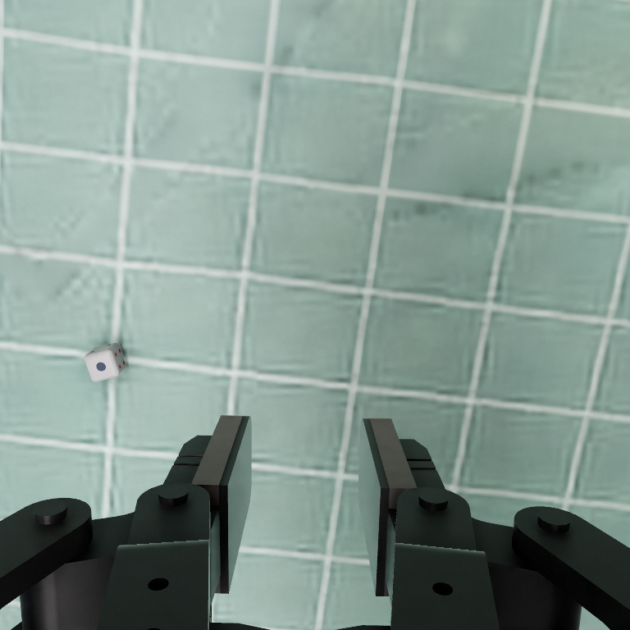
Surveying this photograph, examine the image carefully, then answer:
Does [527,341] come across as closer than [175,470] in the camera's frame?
No

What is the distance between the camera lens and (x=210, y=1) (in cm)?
22.7

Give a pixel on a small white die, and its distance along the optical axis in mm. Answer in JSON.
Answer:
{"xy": [105, 358], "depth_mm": 245}

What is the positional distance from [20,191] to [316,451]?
0.499 ft

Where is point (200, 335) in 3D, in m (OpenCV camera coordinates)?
(-0.045, 0.008, 0.255)

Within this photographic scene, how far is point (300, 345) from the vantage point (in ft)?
0.841

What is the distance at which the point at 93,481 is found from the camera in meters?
0.269

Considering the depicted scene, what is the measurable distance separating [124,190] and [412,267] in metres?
0.112

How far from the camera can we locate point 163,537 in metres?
0.098

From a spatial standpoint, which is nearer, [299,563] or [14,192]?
[14,192]

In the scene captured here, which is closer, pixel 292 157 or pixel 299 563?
pixel 292 157

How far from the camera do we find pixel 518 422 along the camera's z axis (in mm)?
264

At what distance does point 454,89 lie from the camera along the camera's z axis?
0.769ft

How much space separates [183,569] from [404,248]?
0.599ft

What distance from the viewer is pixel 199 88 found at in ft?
0.767

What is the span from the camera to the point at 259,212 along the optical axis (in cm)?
24.4

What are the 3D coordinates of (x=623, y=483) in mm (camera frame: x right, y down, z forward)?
(129, 70, 270)

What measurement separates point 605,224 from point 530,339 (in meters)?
0.052
